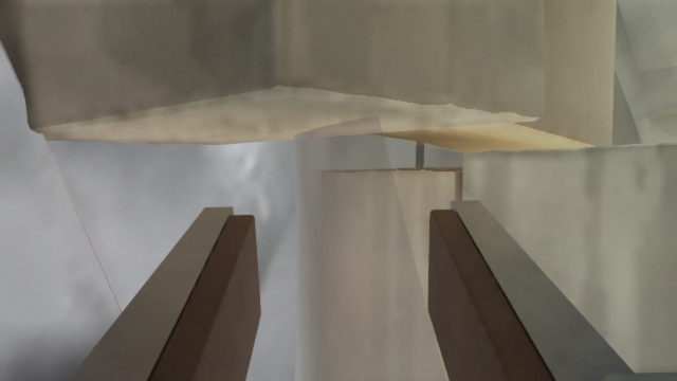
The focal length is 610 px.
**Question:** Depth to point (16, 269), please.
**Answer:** 3.7in.

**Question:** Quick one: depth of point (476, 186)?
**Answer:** 5.1in.

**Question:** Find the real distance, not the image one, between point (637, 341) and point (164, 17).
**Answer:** 3.7in.

